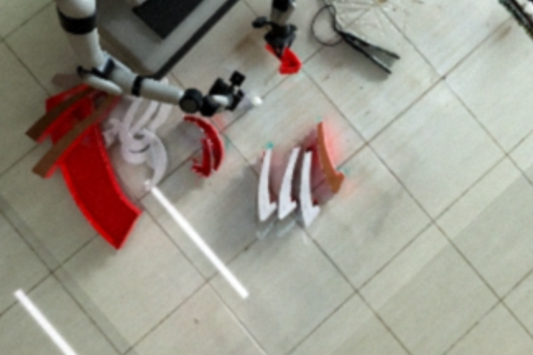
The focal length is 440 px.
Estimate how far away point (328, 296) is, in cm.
165.2
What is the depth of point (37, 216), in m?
1.611
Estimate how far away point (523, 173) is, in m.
1.733
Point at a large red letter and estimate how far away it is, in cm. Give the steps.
Position in the image: (88, 184)
Opposite edges: (76, 202), (116, 182)
Size in pixels = √((116 − 76)² + (202 − 182)²) = 45 px
Actual size ≈ 16.8 cm
Depth = focal length × actual size ÷ size in pixels = 440 × 16.8 ÷ 45 = 164.3 cm
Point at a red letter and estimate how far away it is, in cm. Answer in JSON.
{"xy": [38, 130], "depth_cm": 155.2}
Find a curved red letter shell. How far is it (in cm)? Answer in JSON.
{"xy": [214, 138], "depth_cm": 166.8}
